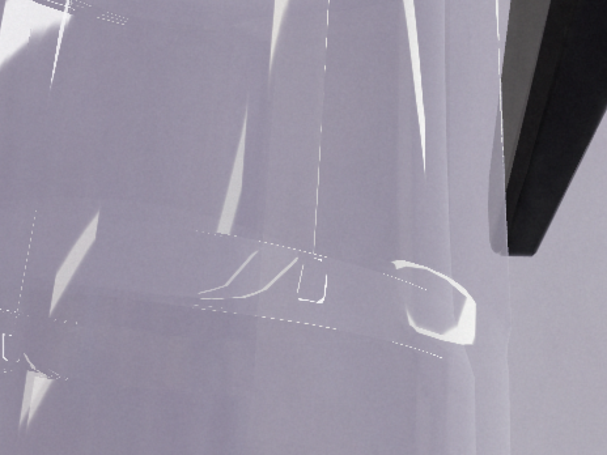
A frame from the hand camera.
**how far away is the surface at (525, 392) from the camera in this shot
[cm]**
roughly 52.8 centimetres

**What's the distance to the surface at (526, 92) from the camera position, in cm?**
roughly 14.8 centimetres

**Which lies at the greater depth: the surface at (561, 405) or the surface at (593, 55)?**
the surface at (561, 405)

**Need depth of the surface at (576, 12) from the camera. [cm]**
roughly 13.8 centimetres

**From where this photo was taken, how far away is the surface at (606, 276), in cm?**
roughly 53.8 centimetres

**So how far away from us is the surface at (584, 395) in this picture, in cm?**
roughly 52.6 centimetres

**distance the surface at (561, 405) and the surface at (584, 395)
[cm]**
roughly 0.8 centimetres

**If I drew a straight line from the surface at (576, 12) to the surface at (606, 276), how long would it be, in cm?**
roughly 41.0 centimetres

